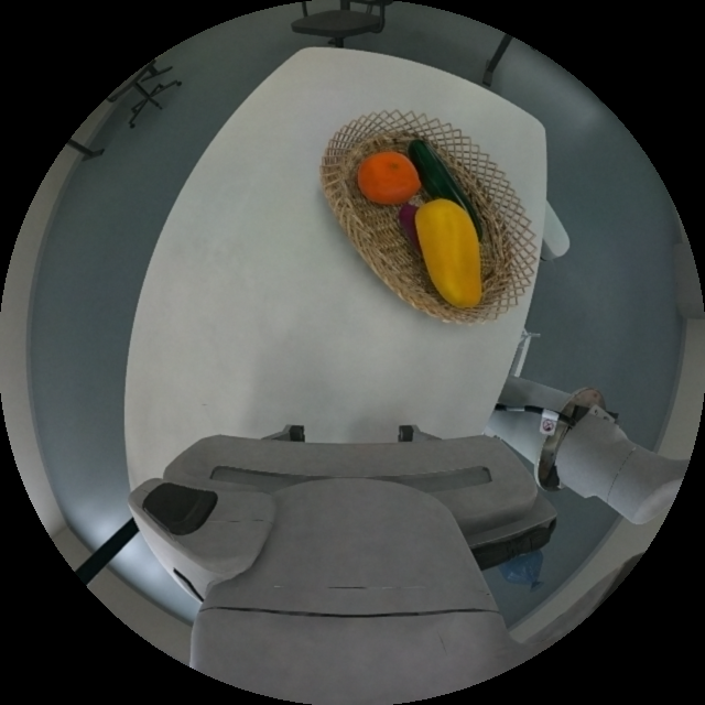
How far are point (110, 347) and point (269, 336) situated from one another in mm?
1699

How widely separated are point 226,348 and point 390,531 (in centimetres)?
31.9

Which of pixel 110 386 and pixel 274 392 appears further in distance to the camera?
pixel 110 386

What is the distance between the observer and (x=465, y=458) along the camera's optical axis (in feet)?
0.383

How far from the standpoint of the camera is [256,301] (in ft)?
0.978

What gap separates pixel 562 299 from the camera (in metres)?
1.021

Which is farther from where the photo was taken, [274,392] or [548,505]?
[274,392]

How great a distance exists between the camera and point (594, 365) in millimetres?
1056

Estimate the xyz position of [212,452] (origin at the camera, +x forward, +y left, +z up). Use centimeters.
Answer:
(11.9, 8.2, -5.8)

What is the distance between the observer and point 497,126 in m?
0.260

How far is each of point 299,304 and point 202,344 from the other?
0.511ft

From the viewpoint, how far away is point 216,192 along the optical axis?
28.1 centimetres

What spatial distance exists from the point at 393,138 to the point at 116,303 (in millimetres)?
1786

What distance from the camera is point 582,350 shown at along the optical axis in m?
1.048

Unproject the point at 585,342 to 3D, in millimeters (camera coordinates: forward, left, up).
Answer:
(1042, -1470, 66)

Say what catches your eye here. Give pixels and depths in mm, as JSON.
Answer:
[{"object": "yellow papaya", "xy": [454, 263], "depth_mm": 221}, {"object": "brown wicker basket", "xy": [367, 227], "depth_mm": 270}, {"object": "orange fruit", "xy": [377, 181], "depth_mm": 231}]

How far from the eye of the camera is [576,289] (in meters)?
1.012

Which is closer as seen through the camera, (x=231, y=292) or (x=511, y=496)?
(x=511, y=496)
